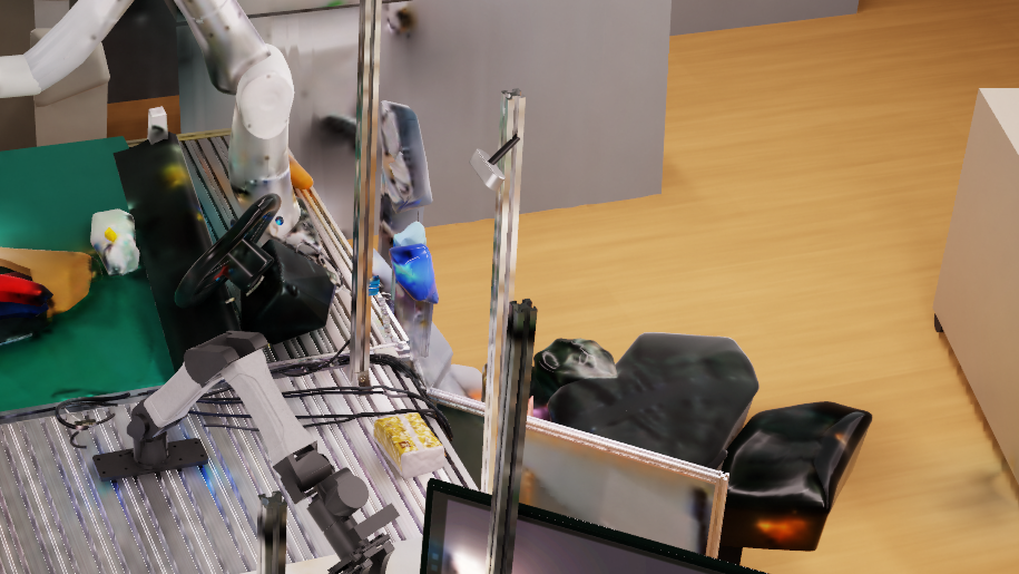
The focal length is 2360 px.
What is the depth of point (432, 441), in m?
4.263
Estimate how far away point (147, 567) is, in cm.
402.2
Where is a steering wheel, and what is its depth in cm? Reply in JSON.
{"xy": [277, 310], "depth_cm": 460.3}
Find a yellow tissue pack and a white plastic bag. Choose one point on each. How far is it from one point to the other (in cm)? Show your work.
Yellow tissue pack: at (397, 437), depth ≈ 425.8 cm
White plastic bag: at (120, 219), depth ≈ 492.5 cm
Offset across the image ≈ 73.0 cm
Depth offset = 492.5 - 425.8 = 66.7 cm
Total distance = sqrt(offset across the image^2 + depth offset^2) = sqrt(73.0^2 + 66.7^2) = 98.9 cm
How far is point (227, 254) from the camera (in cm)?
460.3
